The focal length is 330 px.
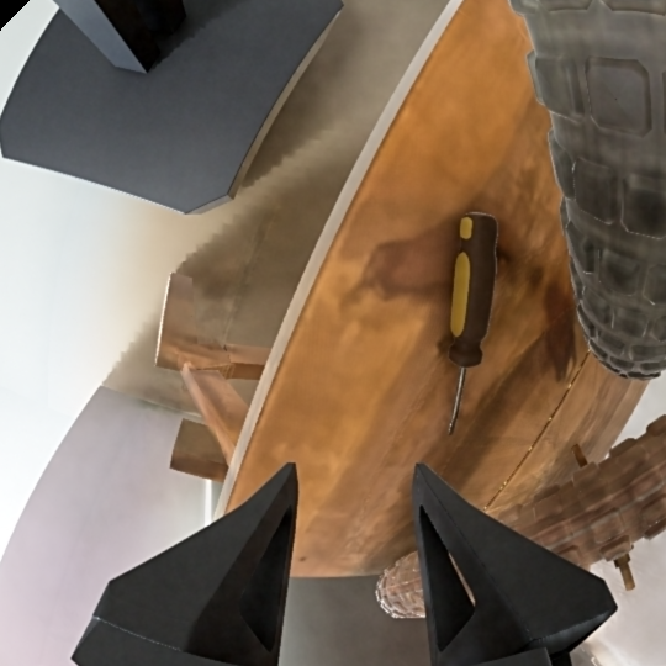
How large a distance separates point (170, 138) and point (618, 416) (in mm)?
833

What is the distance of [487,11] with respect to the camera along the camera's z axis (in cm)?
11.1

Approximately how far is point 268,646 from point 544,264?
0.24 meters

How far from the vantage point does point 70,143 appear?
41.1cm

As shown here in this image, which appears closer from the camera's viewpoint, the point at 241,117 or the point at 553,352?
the point at 553,352

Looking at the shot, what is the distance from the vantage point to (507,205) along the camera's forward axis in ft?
0.53

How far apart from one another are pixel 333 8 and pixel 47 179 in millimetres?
822

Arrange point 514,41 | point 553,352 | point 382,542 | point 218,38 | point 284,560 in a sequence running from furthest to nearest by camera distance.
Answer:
1. point 218,38
2. point 382,542
3. point 553,352
4. point 514,41
5. point 284,560

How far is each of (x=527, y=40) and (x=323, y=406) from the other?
0.878ft

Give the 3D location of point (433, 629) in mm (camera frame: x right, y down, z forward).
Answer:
(27, 83, 62)

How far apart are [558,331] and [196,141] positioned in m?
0.61

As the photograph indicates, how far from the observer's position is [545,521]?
0.333ft

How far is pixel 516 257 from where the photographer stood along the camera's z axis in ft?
0.57

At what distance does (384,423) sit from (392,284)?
0.281 feet

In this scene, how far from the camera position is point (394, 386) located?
7.25 inches

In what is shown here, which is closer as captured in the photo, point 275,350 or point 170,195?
point 275,350

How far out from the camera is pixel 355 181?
0.483 feet

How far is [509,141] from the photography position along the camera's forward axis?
0.15 metres

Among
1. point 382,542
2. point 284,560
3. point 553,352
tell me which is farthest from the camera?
point 382,542

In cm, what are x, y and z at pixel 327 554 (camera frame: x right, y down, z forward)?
(-0.7, 18.7, 23.3)

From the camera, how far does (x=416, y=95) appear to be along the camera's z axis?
0.13m

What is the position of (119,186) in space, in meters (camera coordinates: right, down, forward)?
(-0.398, -0.273, 0.476)

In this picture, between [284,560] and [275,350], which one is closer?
[284,560]
